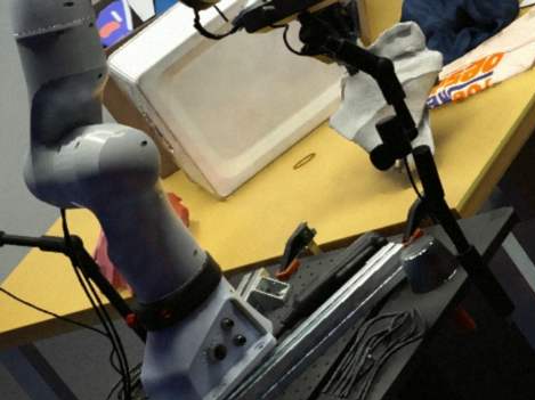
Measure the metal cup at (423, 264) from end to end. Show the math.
Actual span: about 6.9 cm
Opposite edges: (406, 276), (448, 249)
Apparent span = sqrt((448 - 406)^2 + (276 - 249)^2) = 50 px
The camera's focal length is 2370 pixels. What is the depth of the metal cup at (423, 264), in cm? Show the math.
Distance = focal length * actual span / apparent span = 2370 * 6.9 / 50 = 327.1 cm
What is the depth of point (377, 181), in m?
3.732
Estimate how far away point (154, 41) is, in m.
4.046
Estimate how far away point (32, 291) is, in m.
4.275
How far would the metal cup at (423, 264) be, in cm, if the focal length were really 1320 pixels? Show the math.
Distance = focal length * actual span / apparent span = 1320 * 6.9 / 50 = 182.2 cm
